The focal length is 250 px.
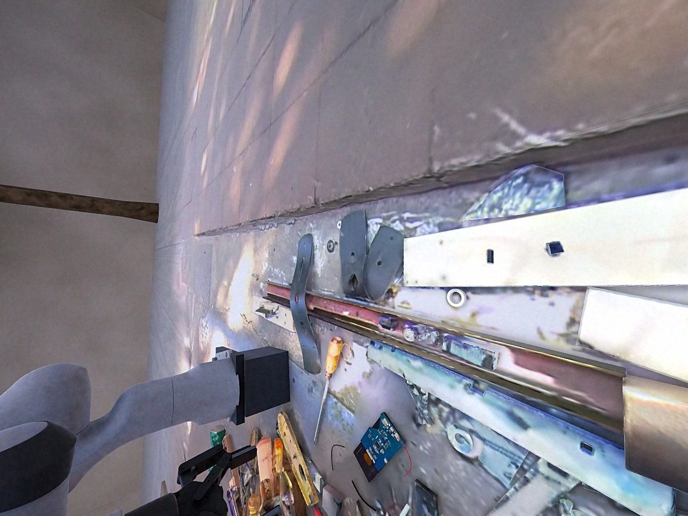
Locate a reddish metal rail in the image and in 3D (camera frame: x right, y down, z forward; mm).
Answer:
(572, 374), at (246, 126, 270)

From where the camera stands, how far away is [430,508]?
0.38 metres

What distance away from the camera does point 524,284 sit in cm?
29.6

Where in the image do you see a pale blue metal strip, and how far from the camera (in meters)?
(528, 434), 0.288 meters

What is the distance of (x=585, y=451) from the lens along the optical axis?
25.4 centimetres

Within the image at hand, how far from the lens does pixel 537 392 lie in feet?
0.95

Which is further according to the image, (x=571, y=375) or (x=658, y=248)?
(x=571, y=375)

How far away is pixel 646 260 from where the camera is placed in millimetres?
228

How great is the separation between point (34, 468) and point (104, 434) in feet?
1.02

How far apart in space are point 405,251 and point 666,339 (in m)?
0.28

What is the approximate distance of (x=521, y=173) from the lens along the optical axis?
1.009 feet

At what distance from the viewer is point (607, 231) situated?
0.25m

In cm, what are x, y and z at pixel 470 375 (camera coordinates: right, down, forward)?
(16.6, 15.5, 33.1)

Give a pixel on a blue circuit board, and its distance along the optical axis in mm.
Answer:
(384, 435), 456 mm

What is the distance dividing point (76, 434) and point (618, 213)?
898 millimetres

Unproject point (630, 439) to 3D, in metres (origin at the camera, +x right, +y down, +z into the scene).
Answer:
(0.241, 0.153, 0.211)

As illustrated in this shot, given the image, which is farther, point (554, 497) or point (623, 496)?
point (554, 497)

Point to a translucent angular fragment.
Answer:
(528,189)

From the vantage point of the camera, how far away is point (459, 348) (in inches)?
13.69

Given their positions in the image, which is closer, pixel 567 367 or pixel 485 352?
pixel 567 367

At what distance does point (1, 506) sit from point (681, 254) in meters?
0.66
